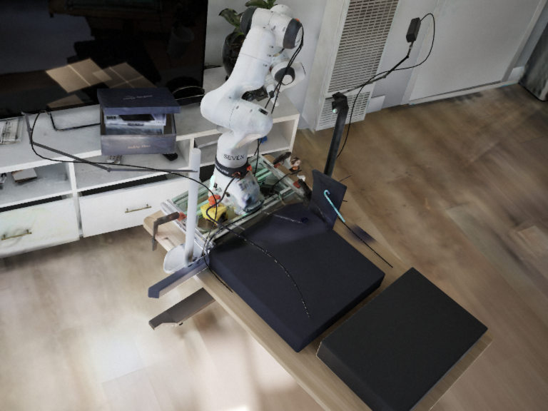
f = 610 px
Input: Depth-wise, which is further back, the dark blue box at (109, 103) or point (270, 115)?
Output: I think the dark blue box at (109, 103).
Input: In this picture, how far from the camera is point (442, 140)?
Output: I'd say 3.98 metres.
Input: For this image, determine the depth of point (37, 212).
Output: The camera is 2.64 metres from point (37, 212).
